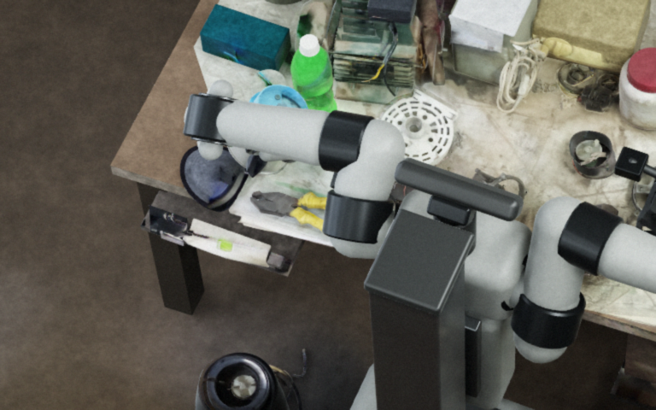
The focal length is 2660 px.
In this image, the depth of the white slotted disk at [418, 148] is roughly 14.4ft.
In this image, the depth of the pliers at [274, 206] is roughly 14.2ft.
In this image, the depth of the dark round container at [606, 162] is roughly 14.2ft.
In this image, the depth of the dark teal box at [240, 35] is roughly 14.6ft.
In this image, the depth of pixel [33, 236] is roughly 16.4ft.
